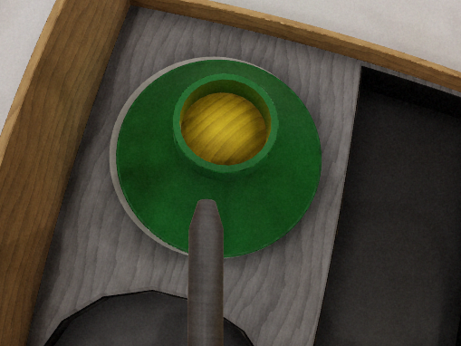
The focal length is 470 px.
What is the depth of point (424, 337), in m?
0.183
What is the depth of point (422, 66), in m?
0.182
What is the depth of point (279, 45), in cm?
18.8
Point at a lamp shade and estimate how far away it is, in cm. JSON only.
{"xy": [284, 176], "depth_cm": 15.5}
